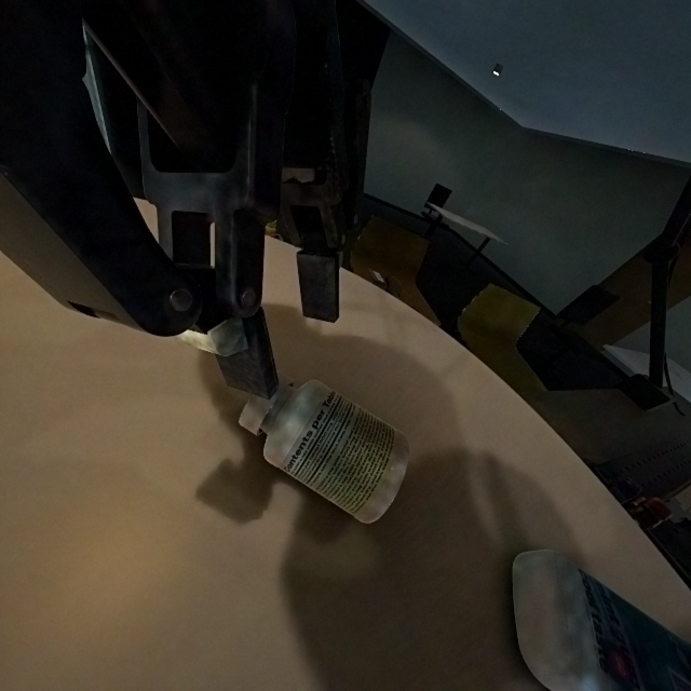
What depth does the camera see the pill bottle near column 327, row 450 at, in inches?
Approximately 4.9 inches.

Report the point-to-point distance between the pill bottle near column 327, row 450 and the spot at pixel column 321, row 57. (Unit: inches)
Approximately 5.7 inches.

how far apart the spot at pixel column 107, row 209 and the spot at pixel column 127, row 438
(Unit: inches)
Approximately 6.1 inches.

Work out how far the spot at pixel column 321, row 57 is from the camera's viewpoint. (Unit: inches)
Approximately 2.6 inches.

